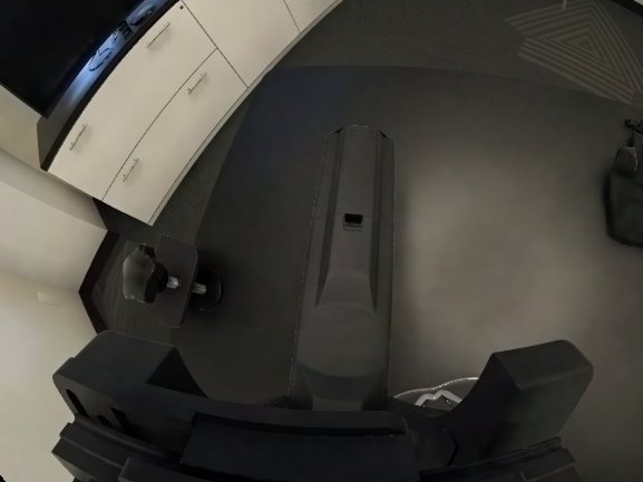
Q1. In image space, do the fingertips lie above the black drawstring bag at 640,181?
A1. no

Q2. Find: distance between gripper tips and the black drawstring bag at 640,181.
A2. 293 millimeters

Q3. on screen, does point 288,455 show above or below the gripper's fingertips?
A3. below

